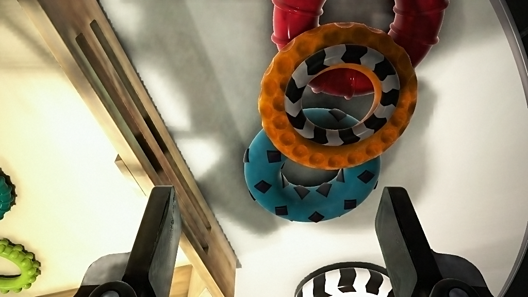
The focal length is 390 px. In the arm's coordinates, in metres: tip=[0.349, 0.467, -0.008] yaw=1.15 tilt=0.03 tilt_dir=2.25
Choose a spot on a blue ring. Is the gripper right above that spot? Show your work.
Blue ring: at (258, 163)
Spot straight below the gripper: (272, 89)
Offset right in the image ≈ -0.008 m
Offset up in the image ≈ -0.064 m
Image right, in the arm's axes = (cos(yaw), sin(yaw)) = (cos(1.15), sin(1.15)) = (0.408, 0.913)
Image up, in the arm's axes = (-sin(yaw), cos(yaw)) = (-0.913, 0.408)
Move = offset right · image right + offset up · image up = -0.008 · (0.408, 0.913) + (-0.064) · (-0.913, 0.408) = (0.055, -0.033) m
Goal = tip + move = (0.349, 0.467) + (0.055, -0.033) = (0.404, 0.434) m
Distance to move = √(0.055² + (-0.033)²) = 0.064 m
Lined up (within 0.02 m)? 0.064 ≥ 0.02, so no
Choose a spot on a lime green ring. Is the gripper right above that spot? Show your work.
Lime green ring: at (11, 252)
Spot straight below the gripper: (272, 89)
Offset right in the image ≈ -0.218 m
Offset up in the image ≈ -0.167 m
Image right, in the arm's axes = (cos(yaw), sin(yaw)) = (cos(1.15), sin(1.15)) = (0.408, 0.913)
Image up, in the arm's axes = (-sin(yaw), cos(yaw)) = (-0.913, 0.408)
Move = offset right · image right + offset up · image up = -0.218 · (0.408, 0.913) + (-0.167) · (-0.913, 0.408) = (0.064, -0.267) m
Goal = tip + move = (0.349, 0.467) + (0.064, -0.267) = (0.413, 0.200) m
Distance to move = √(0.064² + (-0.267)²) = 0.275 m
Lined up (within 0.02 m)? 0.275 ≥ 0.02, so no
